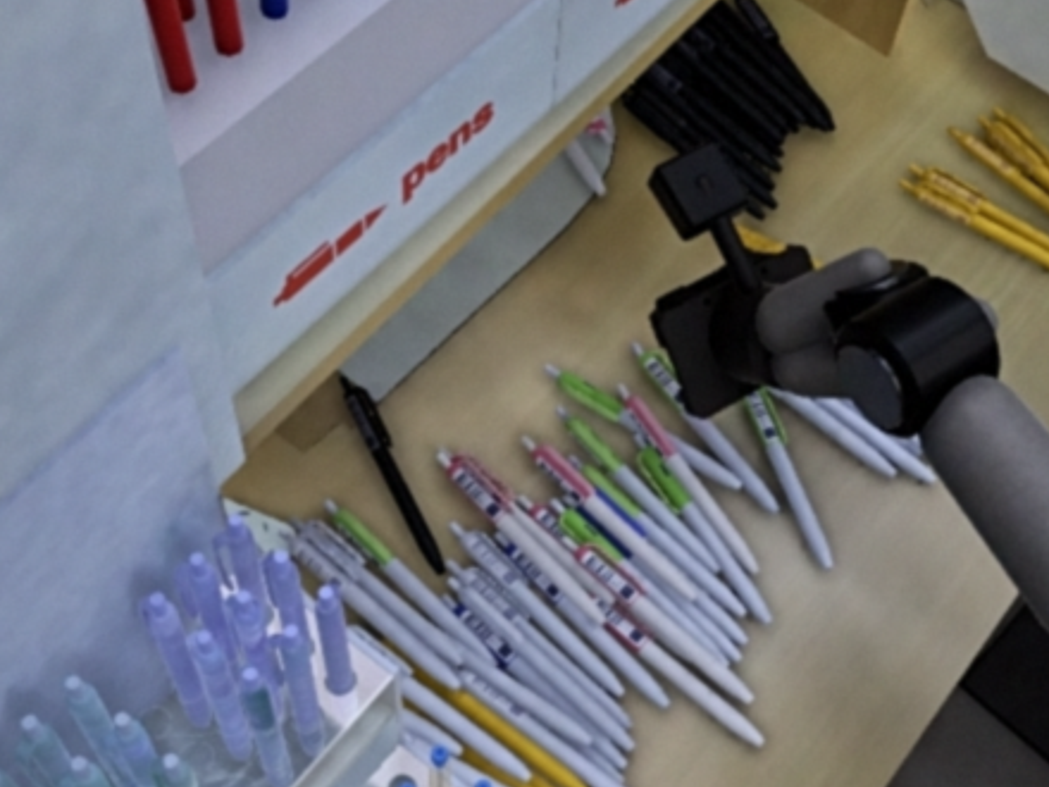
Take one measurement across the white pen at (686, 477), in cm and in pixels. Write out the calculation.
Physical size ≈ 14.5 cm
Edges: (618, 384), (755, 572)
Size in the image = sqrt((755 - 618)^2 + (572 - 384)^2) = 233 px
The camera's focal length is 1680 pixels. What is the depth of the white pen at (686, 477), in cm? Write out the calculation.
Depth = focal length * physical size / size in the image = 1680 * 14.5 / 233 = 104.5 cm
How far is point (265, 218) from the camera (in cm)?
62.1
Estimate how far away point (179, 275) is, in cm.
54.0
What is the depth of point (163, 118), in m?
0.480
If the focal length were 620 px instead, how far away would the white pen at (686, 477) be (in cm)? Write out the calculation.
Depth = focal length * physical size / size in the image = 620 * 14.5 / 233 = 38.6 cm
